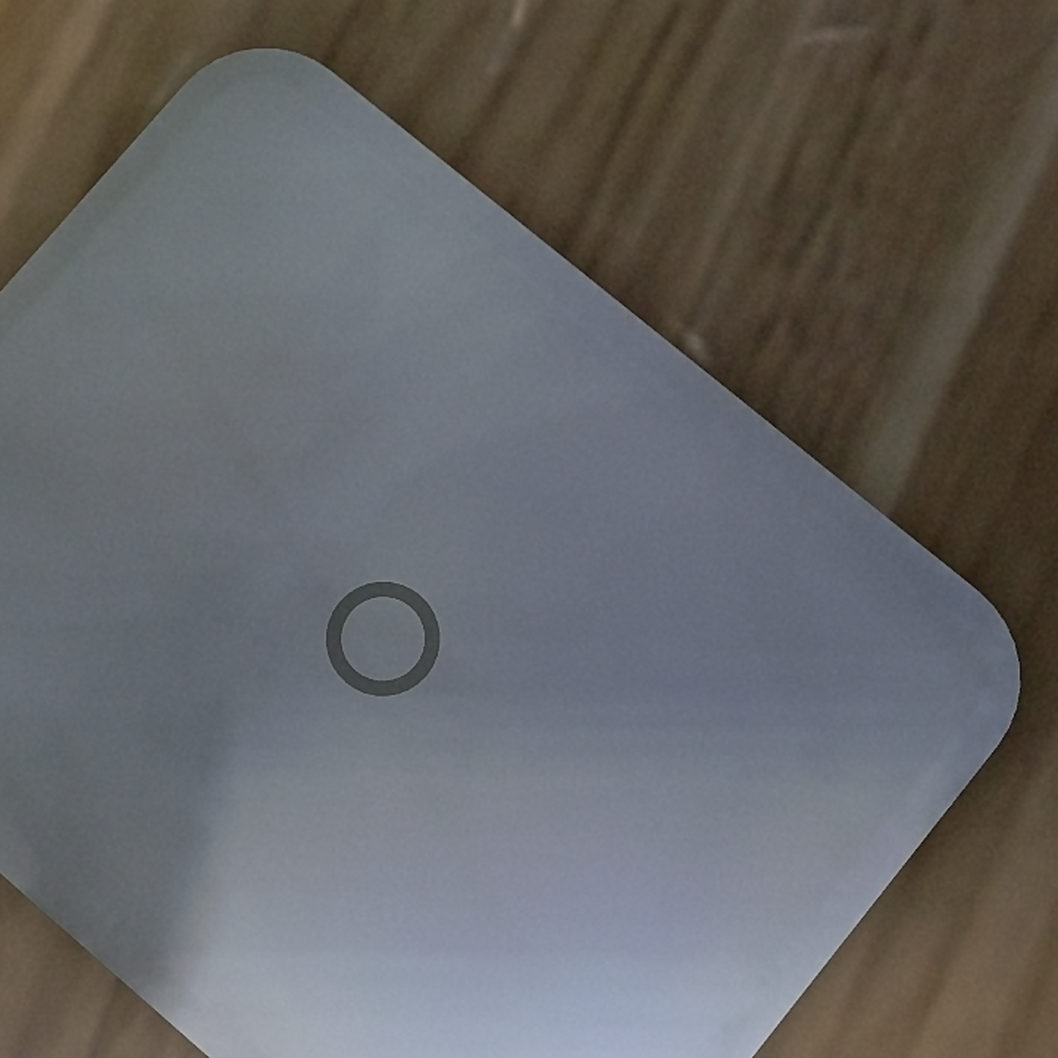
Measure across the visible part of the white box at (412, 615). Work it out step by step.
Real size ~ 7.6 cm
Opposite edges: (120, 979), (647, 324)
Size in pixels = sqrt((647 - 120)**2 + (979 - 324)**2) = 841 px
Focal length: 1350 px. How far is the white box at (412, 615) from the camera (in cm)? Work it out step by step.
Distance = focal length * real size / size in pixels = 1350 * 7.6 / 841 = 12.2 cm
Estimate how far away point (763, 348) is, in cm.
15.4
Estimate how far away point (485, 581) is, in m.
0.123
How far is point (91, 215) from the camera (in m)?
0.128
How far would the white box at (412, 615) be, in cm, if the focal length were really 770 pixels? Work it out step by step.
Distance = focal length * real size / size in pixels = 770 * 7.6 / 841 = 7.0 cm
